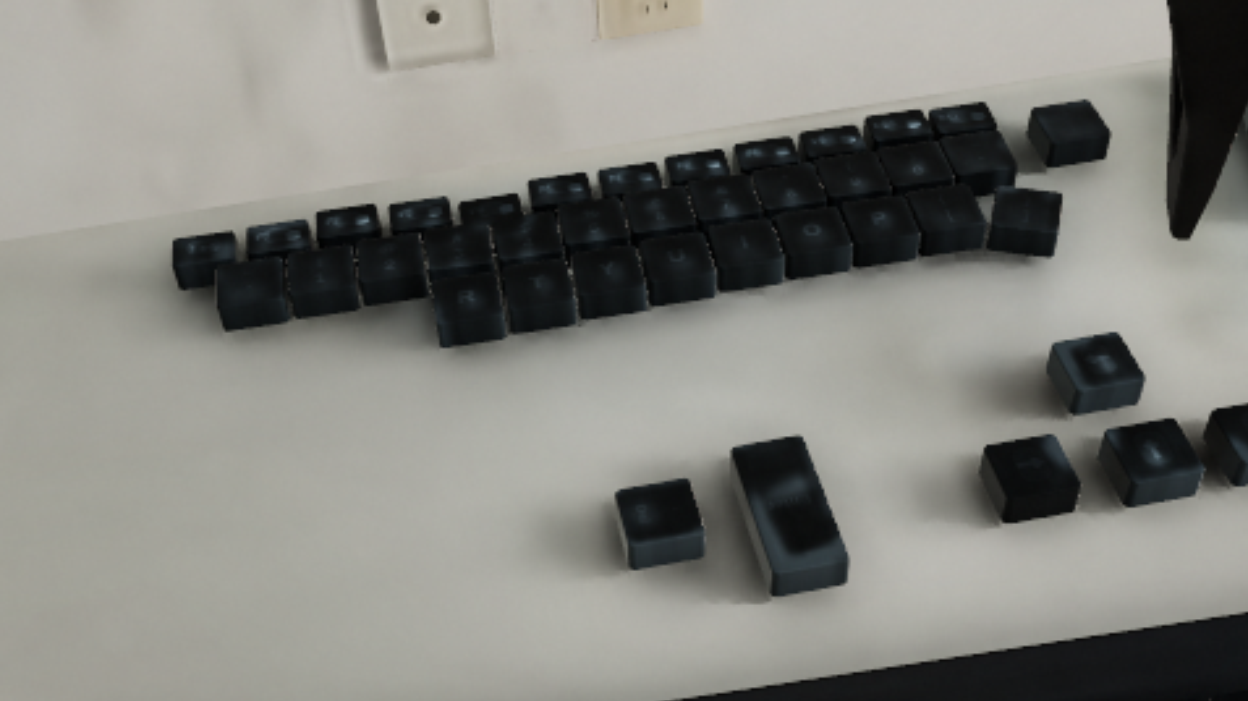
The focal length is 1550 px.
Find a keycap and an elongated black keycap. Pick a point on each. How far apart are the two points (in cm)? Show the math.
Keycap: pixel (1029, 485), depth ~ 31.2 cm
Elongated black keycap: pixel (796, 550), depth ~ 30.5 cm
Offset across the image ~ 4.9 cm
Depth offset = 31.2 - 30.5 = 0.7 cm
Distance = sqrt(offset across the image**2 + depth offset**2) = sqrt(4.9**2 + 0.7**2) = 4.9 cm
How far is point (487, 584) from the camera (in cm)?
31.5
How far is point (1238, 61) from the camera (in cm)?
25.8
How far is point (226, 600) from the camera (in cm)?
31.6
